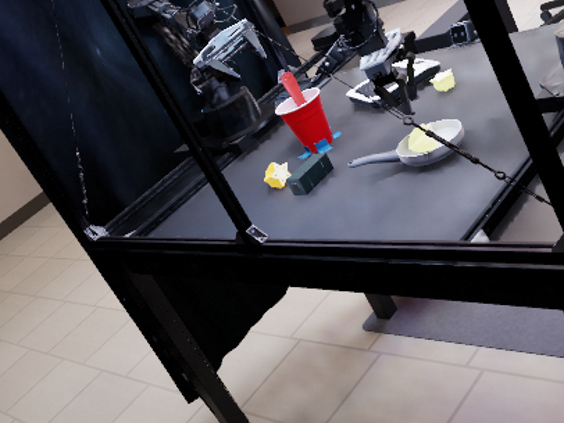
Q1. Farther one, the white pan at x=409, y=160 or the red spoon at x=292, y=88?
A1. The red spoon.

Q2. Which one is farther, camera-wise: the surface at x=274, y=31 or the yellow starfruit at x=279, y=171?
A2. The surface at x=274, y=31.

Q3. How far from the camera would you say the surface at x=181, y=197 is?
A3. 1.72 m.

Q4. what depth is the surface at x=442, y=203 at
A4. 1.15 m.

